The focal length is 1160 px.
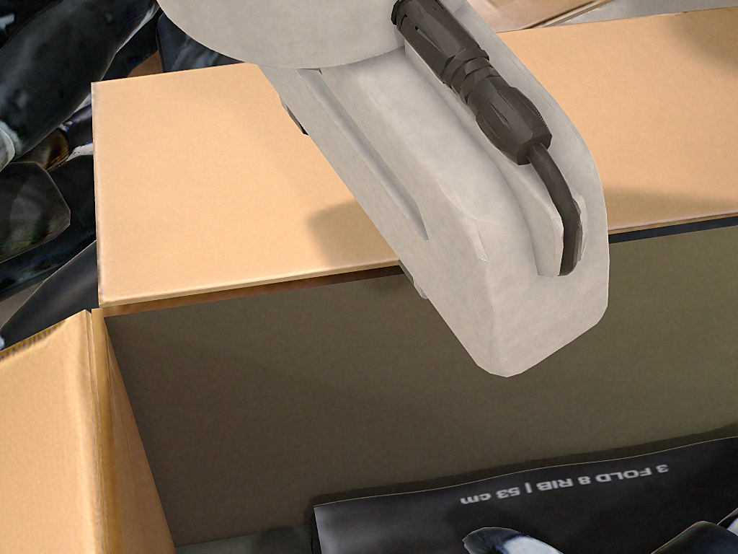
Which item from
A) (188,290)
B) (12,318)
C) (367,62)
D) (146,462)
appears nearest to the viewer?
(367,62)

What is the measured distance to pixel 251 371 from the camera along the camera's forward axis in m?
0.492

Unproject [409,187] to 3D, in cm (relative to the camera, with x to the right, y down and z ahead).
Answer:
(0.9, -2.0, 26.4)

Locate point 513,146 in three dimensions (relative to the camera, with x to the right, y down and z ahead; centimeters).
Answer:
(2.9, -2.6, 23.0)

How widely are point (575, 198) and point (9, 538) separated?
0.840 ft

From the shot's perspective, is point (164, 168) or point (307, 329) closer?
point (307, 329)

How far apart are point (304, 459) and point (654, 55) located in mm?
268

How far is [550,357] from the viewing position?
535 millimetres

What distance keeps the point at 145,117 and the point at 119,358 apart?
141 millimetres

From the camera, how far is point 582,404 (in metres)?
0.586

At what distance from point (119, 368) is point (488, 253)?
0.256 m

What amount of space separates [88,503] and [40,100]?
33.6 centimetres

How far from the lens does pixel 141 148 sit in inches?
20.88

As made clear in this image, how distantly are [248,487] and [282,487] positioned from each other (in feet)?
0.061

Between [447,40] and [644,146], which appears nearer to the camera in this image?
[447,40]

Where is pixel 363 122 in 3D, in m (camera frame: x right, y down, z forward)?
(-0.001, -0.036, 0.269)

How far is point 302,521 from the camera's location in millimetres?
645

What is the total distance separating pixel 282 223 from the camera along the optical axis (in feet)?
1.566

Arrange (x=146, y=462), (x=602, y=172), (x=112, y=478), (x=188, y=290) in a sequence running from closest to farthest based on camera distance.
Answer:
(x=112, y=478)
(x=188, y=290)
(x=602, y=172)
(x=146, y=462)

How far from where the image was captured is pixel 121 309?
437 millimetres

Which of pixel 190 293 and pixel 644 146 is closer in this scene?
pixel 190 293

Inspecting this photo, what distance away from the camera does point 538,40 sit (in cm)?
60.7

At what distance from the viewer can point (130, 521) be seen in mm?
425
